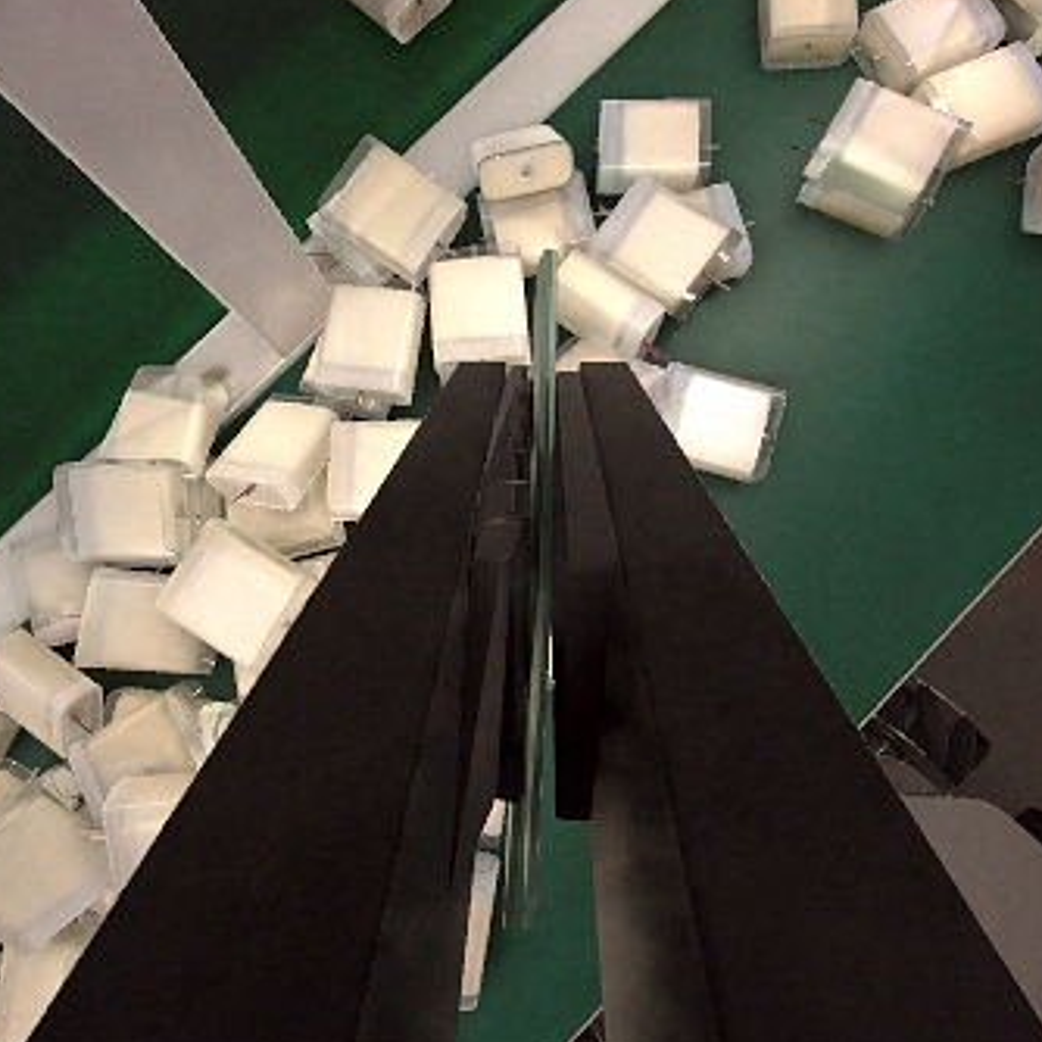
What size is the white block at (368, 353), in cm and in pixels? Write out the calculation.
Physical span ≈ 5.5 cm
Edges: (360, 405), (380, 278)
Span in pixels = √((380 − 360)² + (405 − 278)²) = 129 px
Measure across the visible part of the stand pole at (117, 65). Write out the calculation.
Physical span ≈ 3.9 cm
Edges: (50, 137), (155, 26)
Span in pixels = √((155 − 50)² + (137 − 26)²) = 153 px
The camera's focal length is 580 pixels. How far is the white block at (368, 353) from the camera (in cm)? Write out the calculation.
Distance = focal length × physical span / span in pixels = 580 × 5.5 / 129 = 24.7 cm
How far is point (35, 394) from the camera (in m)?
0.29
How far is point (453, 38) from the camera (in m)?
0.31
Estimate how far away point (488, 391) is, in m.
0.07
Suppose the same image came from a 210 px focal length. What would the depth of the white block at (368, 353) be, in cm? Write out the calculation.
Distance = focal length × physical span / span in pixels = 210 × 5.5 / 129 = 9.0 cm
